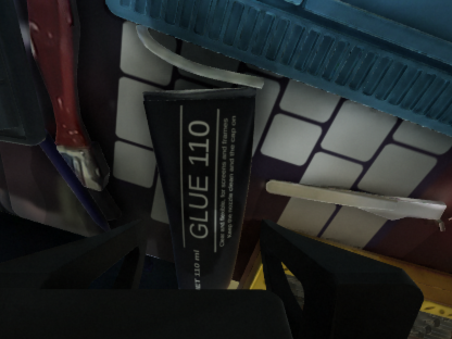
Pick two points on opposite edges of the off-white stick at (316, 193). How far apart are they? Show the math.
True size ≈ 7.2 cm
Opposite edges: (266, 186), (396, 204)
Apparent size = √((396 - 266)² + (204 - 186)²) = 131 px
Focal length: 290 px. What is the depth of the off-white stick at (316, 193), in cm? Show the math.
Distance from the camera = focal length × true size / apparent size = 290 × 7.2 / 131 = 15.9 cm
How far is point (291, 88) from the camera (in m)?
0.141
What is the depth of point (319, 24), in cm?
12.1
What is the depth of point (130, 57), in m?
0.144
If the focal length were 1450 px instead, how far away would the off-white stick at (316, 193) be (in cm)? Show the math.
Distance from the camera = focal length × true size / apparent size = 1450 × 7.2 / 131 = 79.7 cm
